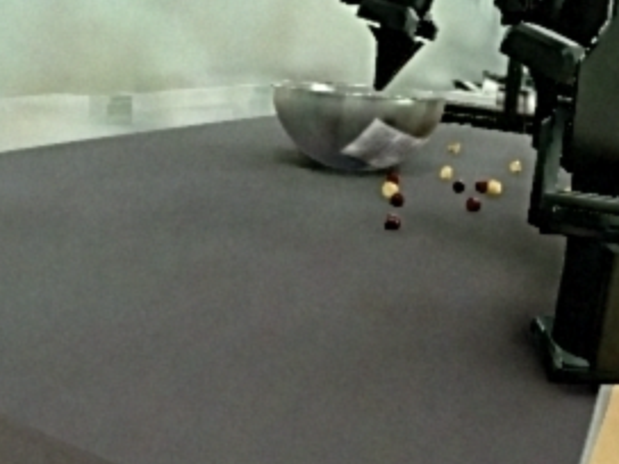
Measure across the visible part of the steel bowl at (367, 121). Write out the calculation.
Physical size ~ 17.2 cm
Edge pixels: (280, 120), (432, 133)
Size in the image = sqrt((432 - 280)**2 + (133 - 120)**2) = 153 px
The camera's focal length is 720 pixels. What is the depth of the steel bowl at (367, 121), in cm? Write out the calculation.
Depth = focal length * physical size / size in the image = 720 * 17.2 / 153 = 80.9 cm
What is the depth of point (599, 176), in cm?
31.5
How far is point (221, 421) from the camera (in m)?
0.265
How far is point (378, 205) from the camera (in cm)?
65.2
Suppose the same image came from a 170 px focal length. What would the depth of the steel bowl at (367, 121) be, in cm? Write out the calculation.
Depth = focal length * physical size / size in the image = 170 * 17.2 / 153 = 19.1 cm
